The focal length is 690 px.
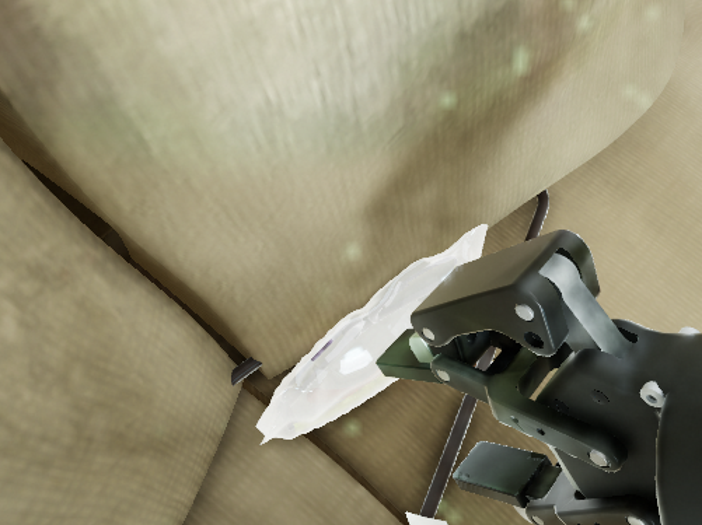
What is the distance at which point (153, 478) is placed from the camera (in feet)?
0.91

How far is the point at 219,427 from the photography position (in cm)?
33.0

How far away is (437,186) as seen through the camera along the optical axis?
0.30m

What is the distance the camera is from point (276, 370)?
359 mm

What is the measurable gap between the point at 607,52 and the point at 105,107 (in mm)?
229

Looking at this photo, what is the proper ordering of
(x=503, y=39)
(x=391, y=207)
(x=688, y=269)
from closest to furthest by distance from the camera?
1. (x=503, y=39)
2. (x=391, y=207)
3. (x=688, y=269)

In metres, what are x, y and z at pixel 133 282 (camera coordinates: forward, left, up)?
(0.267, 0.084, -0.007)

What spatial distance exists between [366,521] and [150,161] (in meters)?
0.22

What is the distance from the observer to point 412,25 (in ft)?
0.69

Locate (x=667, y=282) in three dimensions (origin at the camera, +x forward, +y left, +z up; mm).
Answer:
(416, -191, -12)

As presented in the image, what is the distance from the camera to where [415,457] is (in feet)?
1.19

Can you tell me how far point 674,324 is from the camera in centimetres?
40.5

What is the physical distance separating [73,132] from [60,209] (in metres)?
0.04

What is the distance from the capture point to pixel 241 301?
304 mm

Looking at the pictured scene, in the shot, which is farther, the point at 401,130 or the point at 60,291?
the point at 401,130

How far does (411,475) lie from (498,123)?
0.19m

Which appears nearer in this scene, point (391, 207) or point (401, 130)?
point (401, 130)
